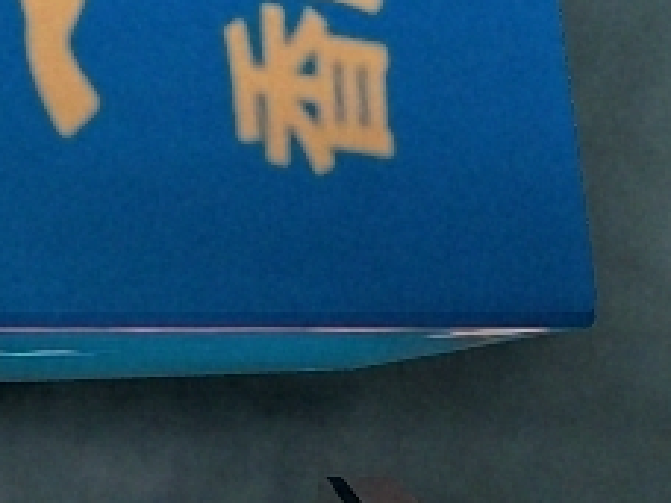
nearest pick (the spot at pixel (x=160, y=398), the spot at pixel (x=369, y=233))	spot at pixel (x=369, y=233)
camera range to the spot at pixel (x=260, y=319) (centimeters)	7.9
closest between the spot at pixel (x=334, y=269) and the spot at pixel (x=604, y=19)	spot at pixel (x=334, y=269)
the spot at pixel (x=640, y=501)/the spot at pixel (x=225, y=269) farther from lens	spot at pixel (x=640, y=501)
